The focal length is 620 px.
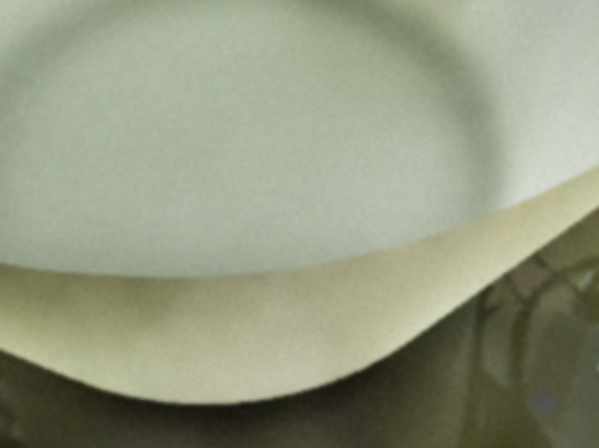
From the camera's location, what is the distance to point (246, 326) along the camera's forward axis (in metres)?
0.025

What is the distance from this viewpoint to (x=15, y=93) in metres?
0.073

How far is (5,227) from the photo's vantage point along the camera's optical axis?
64 millimetres

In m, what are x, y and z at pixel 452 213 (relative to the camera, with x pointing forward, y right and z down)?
(0.066, 0.017, -0.002)

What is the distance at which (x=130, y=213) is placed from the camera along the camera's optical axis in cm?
6.5

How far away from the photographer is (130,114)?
72 mm

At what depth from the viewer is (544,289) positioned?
2.46 inches

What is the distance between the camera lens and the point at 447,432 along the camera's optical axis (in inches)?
2.19

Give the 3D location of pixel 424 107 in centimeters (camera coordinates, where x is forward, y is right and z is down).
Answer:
(7.4, 1.6, -1.5)

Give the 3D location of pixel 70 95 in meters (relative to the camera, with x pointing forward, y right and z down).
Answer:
(0.073, -0.026, -0.016)

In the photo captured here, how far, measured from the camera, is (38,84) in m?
0.074

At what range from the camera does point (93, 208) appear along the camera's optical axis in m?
0.066
